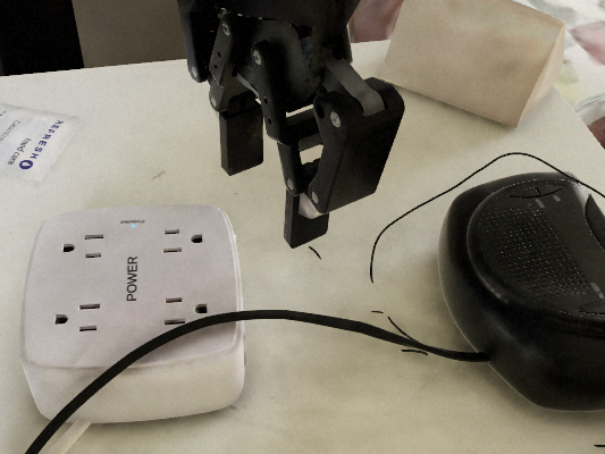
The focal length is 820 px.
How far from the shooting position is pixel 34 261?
386 mm

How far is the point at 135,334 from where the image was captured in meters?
0.357

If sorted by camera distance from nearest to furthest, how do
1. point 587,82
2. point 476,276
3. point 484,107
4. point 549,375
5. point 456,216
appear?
point 549,375 → point 476,276 → point 456,216 → point 484,107 → point 587,82

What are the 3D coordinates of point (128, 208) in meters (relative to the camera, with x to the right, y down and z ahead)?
(-0.088, -0.010, 0.415)

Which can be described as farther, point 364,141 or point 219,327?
point 219,327

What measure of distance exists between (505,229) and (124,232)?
0.187 meters

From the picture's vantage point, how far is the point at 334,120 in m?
0.303

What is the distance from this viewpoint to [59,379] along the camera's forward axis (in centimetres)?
34.5

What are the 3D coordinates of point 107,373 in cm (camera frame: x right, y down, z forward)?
(-8.1, 6.1, 33.7)

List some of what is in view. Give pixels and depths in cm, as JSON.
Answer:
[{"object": "black alarm clock", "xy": [547, 286], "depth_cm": 37.6}]

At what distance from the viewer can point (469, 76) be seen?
0.545 meters

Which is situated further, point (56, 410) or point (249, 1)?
point (56, 410)

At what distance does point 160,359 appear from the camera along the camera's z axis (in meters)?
0.347

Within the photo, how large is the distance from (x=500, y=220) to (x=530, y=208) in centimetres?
2.0

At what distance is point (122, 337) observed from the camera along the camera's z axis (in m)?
0.355

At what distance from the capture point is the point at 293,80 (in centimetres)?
32.3

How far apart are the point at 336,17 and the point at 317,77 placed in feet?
0.077

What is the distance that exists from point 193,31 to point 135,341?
147 millimetres
